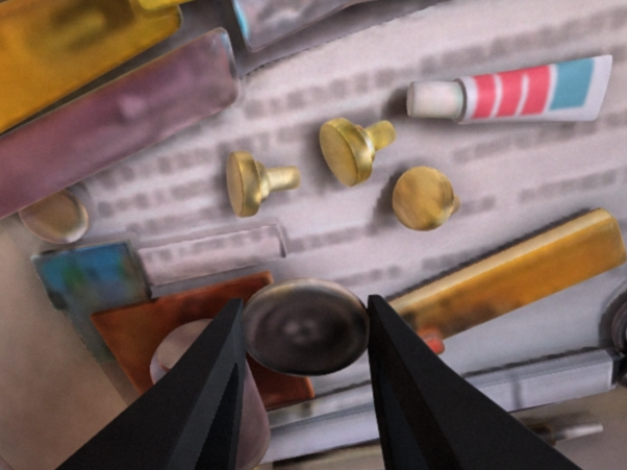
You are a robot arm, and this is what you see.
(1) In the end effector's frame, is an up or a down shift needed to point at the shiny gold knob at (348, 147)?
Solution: Up
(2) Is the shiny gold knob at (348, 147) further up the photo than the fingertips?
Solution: Yes
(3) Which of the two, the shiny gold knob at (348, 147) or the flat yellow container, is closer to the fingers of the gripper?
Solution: The shiny gold knob
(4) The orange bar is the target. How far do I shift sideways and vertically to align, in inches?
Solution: Right by 2.9 in; up by 0.1 in
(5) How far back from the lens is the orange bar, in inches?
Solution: Roughly 4.9 in
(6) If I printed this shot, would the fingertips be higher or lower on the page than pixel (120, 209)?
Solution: Lower
